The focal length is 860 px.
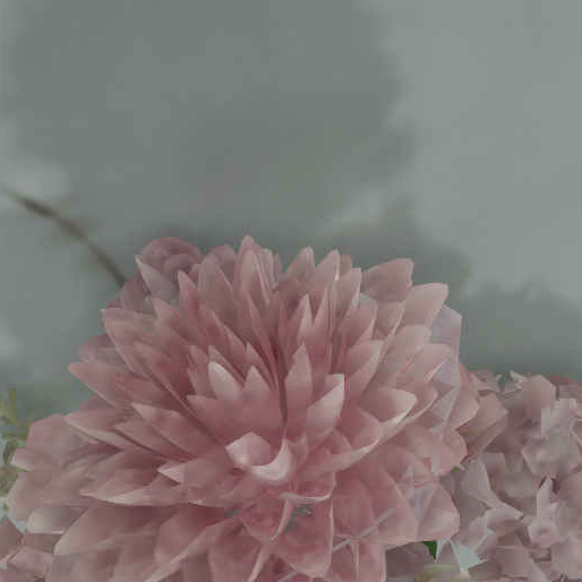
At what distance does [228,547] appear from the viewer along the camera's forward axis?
11.9 centimetres

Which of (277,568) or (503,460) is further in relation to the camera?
(503,460)

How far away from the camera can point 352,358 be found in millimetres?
121

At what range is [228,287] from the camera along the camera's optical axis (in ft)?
0.446

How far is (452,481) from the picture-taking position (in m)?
0.137

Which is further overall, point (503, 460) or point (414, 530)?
point (503, 460)

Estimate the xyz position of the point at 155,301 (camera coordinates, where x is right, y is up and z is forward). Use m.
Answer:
(-0.020, -0.002, 0.131)

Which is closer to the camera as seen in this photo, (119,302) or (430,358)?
(430,358)

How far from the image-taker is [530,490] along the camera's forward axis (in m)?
0.170

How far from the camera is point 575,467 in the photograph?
17.5 centimetres

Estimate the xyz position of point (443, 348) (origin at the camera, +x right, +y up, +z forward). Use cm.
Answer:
(2.1, -0.8, 12.1)

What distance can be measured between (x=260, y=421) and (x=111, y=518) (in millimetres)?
26

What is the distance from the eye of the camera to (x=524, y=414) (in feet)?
0.594

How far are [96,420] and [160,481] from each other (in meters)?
0.015

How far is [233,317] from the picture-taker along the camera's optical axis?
0.454ft

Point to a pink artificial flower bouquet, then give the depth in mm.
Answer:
(264, 515), 123 mm

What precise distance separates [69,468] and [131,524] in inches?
0.58

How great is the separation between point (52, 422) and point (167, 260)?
0.041 meters
